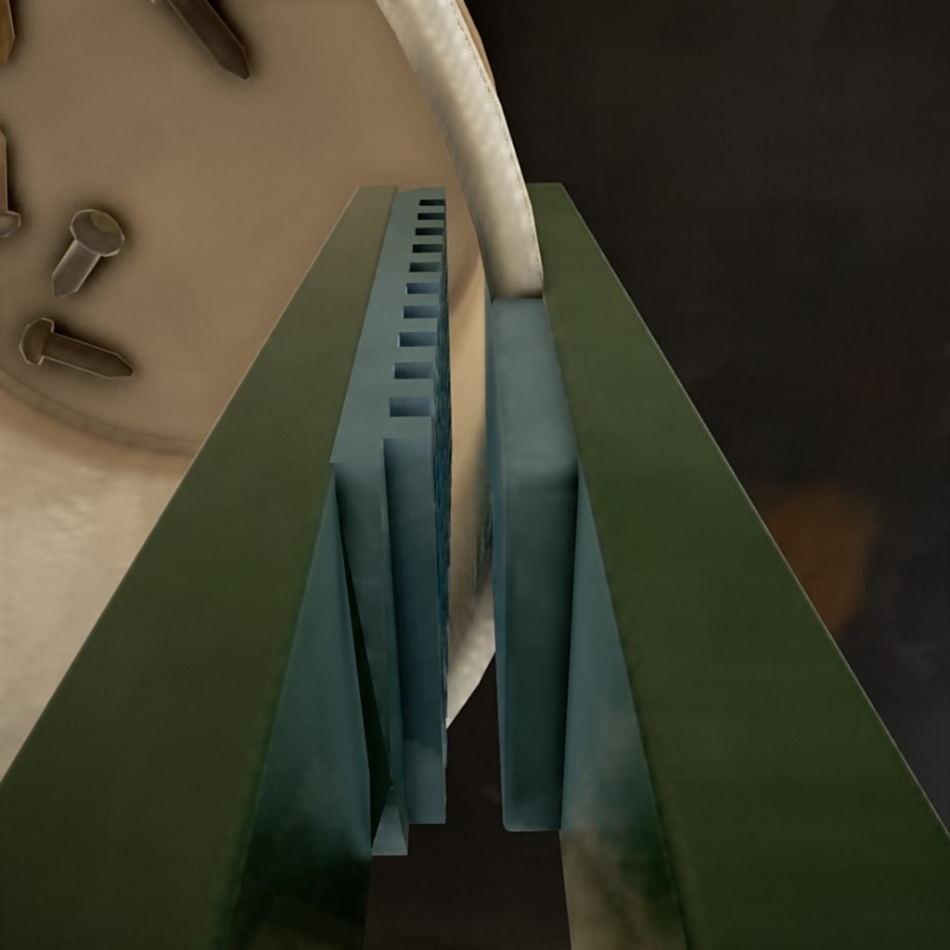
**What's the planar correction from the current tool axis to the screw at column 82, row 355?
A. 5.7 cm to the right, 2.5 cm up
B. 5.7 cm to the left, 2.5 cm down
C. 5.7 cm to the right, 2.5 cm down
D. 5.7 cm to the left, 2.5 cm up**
B.

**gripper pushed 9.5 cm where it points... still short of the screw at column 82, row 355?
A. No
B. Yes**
A.

